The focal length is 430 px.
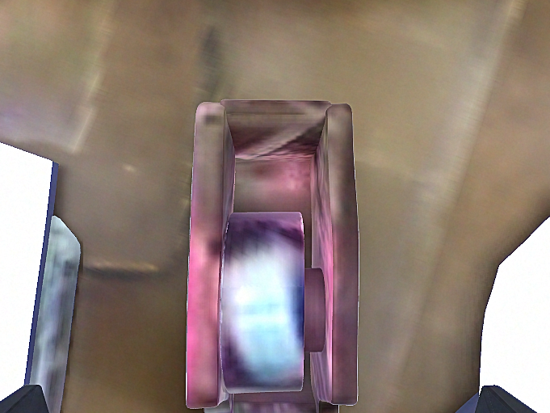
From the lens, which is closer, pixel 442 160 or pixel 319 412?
pixel 319 412

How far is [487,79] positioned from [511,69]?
0.042 feet

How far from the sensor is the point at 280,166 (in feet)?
0.595

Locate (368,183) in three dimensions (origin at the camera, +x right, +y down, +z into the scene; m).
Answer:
(0.044, -0.011, 0.203)

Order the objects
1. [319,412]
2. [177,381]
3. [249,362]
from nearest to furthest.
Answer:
[249,362] → [319,412] → [177,381]

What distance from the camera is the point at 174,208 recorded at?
7.89 inches

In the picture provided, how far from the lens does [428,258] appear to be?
199 mm

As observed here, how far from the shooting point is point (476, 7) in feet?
0.699

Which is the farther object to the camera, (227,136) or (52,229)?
(52,229)

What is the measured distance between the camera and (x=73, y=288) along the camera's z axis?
0.636ft

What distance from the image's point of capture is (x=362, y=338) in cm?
19.5

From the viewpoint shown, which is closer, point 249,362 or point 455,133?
point 249,362

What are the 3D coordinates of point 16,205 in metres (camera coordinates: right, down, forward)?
(-0.116, 0.000, 0.193)

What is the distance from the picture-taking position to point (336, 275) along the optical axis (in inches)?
4.81

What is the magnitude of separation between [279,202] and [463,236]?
0.289ft

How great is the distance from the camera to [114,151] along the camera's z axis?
0.203m

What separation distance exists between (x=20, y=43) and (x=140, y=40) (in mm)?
58

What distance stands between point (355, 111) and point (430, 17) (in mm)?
60

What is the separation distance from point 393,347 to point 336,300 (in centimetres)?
8.9

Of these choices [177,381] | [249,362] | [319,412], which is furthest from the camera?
[177,381]

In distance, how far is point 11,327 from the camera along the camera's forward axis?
7.36 inches

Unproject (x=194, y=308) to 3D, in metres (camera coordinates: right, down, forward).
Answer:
(-0.022, 0.028, 0.121)
